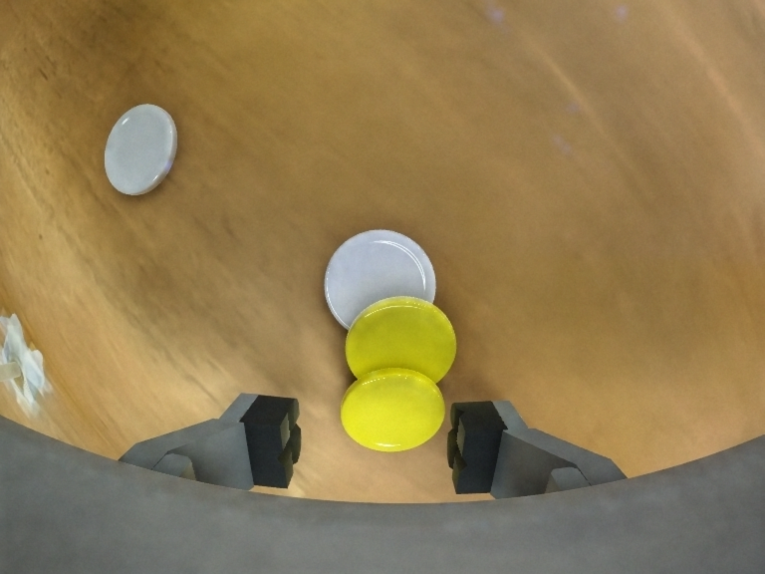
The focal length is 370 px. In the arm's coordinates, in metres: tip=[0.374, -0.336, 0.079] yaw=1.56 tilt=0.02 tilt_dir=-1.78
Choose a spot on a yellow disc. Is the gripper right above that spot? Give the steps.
Yellow disc: pixel (414, 402)
Going straight down, the gripper lands at: (375, 411)
Offset right in the image ≈ 0.011 m
Offset up in the image ≈ 0.003 m
Image right, in the arm's axes = (cos(yaw), sin(yaw)) = (cos(1.56), sin(1.56)) = (0.011, 1.000)
Image up, in the arm's axes = (-sin(yaw), cos(yaw)) = (-1.000, 0.011)
Move = offset right × image right + offset up × image up = 0.011 × (0.011, 1.000) + 0.003 × (-1.000, 0.011) = (-0.003, 0.011) m
Target = tip + move = (0.374, -0.336) + (-0.003, 0.011) = (0.371, -0.325) m
Length of the move = √((-0.003)² + 0.011²) = 0.011 m
Lined up (within 0.02 m)? 0.011 < 0.02, so yes
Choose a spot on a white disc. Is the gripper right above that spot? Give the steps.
White disc: pixel (144, 127)
Going straight down, the gripper lands at: (375, 411)
Offset right in the image ≈ -0.074 m
Offset up in the image ≈ 0.082 m
Image right, in the arm's axes = (cos(yaw), sin(yaw)) = (cos(1.56), sin(1.56)) = (0.011, 1.000)
Image up, in the arm's axes = (-sin(yaw), cos(yaw)) = (-1.000, 0.011)
Move = offset right × image right + offset up × image up = -0.074 × (0.011, 1.000) + 0.082 × (-1.000, 0.011) = (-0.083, -0.073) m
Target = tip + move = (0.374, -0.336) + (-0.083, -0.073) = (0.291, -0.409) m
Length of the move = √((-0.083)² + (-0.073)²) = 0.111 m
Lined up (within 0.02 m)? 0.111 ≥ 0.02, so no
